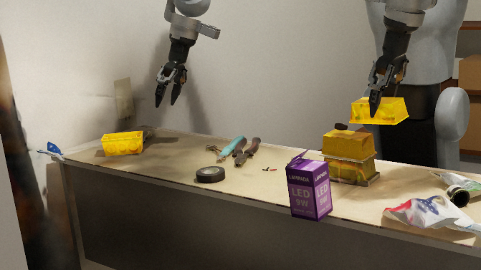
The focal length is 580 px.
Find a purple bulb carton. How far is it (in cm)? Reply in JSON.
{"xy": [304, 186], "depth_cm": 104.5}
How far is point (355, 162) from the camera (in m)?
1.216
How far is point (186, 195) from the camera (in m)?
1.375
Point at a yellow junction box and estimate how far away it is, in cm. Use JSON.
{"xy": [391, 116], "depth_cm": 113.9}
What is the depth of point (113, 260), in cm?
162.5
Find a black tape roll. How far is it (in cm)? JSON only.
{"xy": [208, 176], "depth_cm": 128.8}
